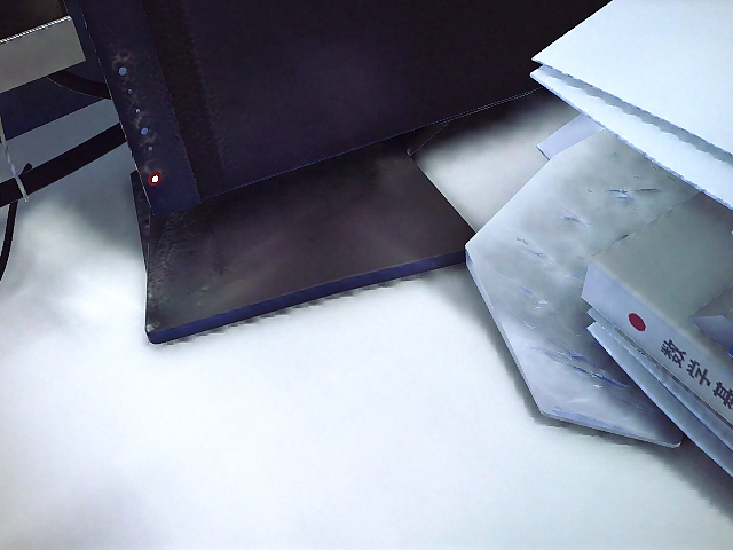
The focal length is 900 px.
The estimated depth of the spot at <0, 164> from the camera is four hundred seventy millimetres.
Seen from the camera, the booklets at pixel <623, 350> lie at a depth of three hundred twenty-eight millimetres.
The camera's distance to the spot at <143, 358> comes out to three hundred seventy-two millimetres.
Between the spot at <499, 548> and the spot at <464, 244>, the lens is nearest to the spot at <499, 548>.
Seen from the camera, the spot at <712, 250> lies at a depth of three hundred twenty-four millimetres.
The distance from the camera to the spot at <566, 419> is three hundred thirty-two millimetres.
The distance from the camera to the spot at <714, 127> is two hundred sixty-four millimetres.
